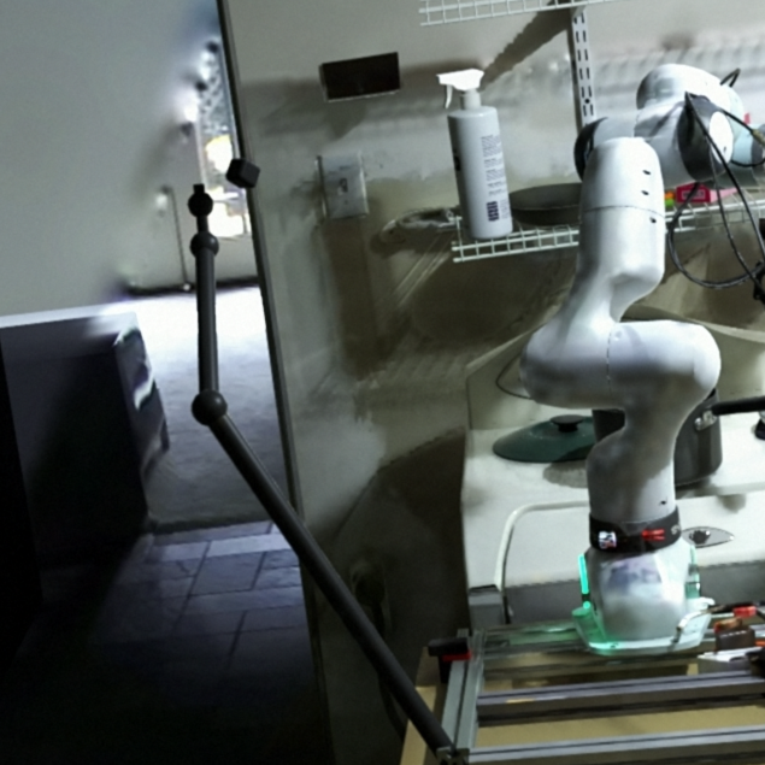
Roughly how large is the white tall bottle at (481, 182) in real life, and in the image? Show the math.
True size ≈ 21.2 cm
Edge pixels: (471, 109), (489, 239)
Size in pixels = √((489 − 471)² + (239 − 109)²) = 131 px
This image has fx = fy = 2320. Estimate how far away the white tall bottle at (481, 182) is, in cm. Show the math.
Depth = focal length × true size / size in pixels = 2320 × 21.2 / 131 = 375.5 cm
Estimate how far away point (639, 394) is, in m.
2.91
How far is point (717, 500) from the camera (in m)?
3.32
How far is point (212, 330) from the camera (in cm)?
281.1
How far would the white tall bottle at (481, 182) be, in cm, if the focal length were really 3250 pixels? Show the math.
Depth = focal length × true size / size in pixels = 3250 × 21.2 / 131 = 526.0 cm
